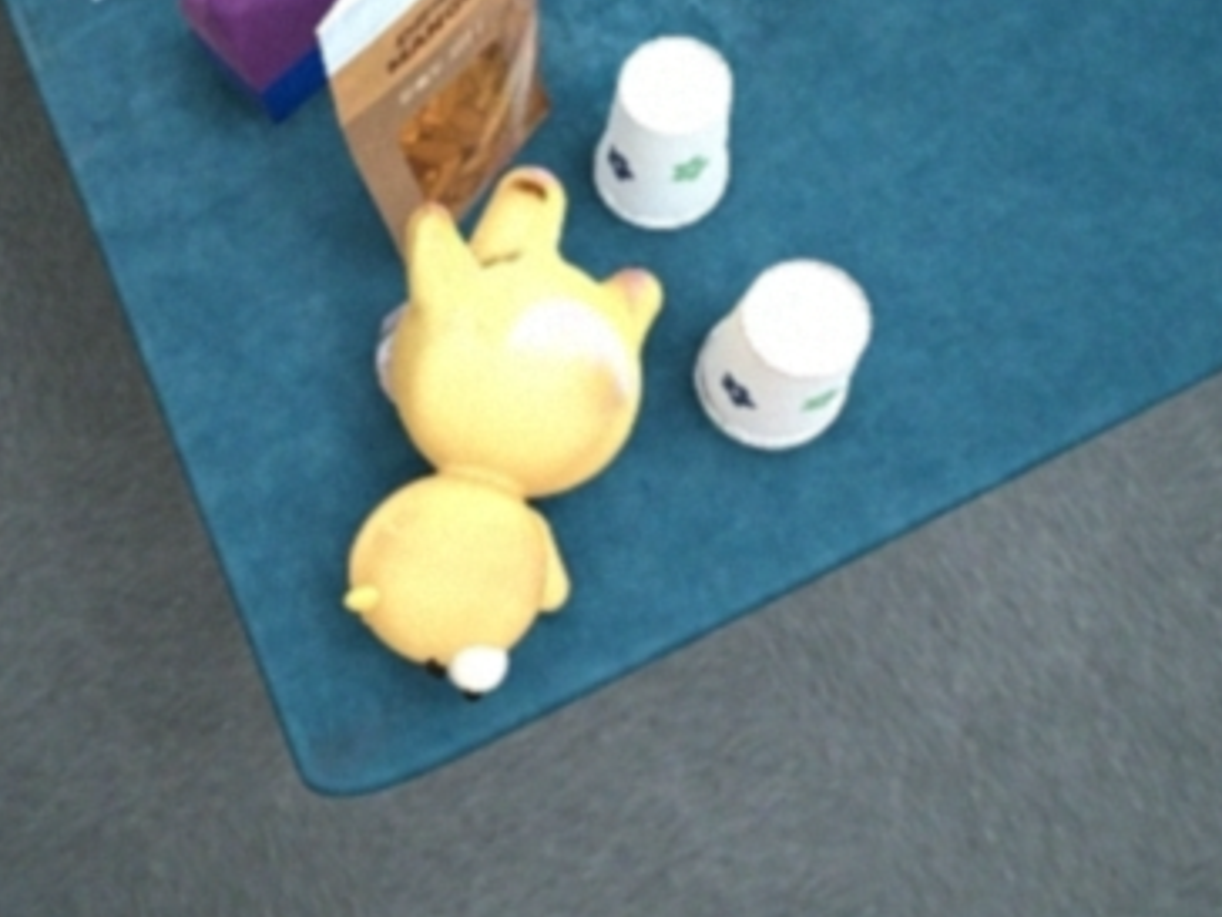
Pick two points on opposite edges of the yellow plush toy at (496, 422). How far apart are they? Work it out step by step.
Real size ≈ 23.1 cm
Endpoints: (433, 675), (557, 178)
Size in the image = √((557 − 433)² + (675 − 178)²) = 512 px
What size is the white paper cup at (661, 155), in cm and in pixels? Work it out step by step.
Real size ≈ 10.6 cm
Endpoints: (658, 228), (666, 37)
Size in the image = √((666 − 658)² + (228 − 37)²) = 191 px
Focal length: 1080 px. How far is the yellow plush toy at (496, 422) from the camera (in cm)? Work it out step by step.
Depth = focal length × real size / size in the image = 1080 × 23.1 / 512 = 48.7 cm
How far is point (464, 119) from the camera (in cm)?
53.8
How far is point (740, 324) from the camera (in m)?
0.490
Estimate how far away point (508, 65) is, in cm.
54.4
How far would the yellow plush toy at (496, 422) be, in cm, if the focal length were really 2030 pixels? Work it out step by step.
Depth = focal length × real size / size in the image = 2030 × 23.1 / 512 = 91.6 cm
